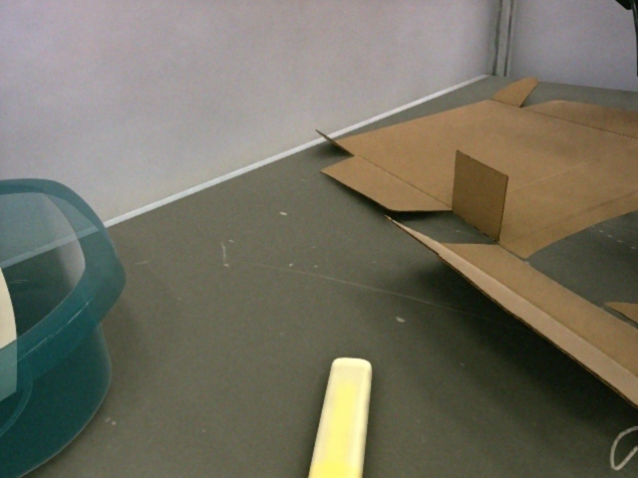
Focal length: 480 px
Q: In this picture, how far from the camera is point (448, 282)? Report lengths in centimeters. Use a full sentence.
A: Along the camera's viewing axis, point (448, 282) is 34.4 centimetres out.
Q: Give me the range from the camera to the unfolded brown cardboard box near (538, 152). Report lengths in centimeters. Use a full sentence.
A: The unfolded brown cardboard box near (538, 152) sits 51.1 centimetres from the camera.
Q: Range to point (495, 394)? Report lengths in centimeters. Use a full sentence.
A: The depth at point (495, 394) is 25.6 centimetres.
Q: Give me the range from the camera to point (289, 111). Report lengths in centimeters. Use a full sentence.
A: From where the picture was taken, point (289, 111) is about 62.2 centimetres away.
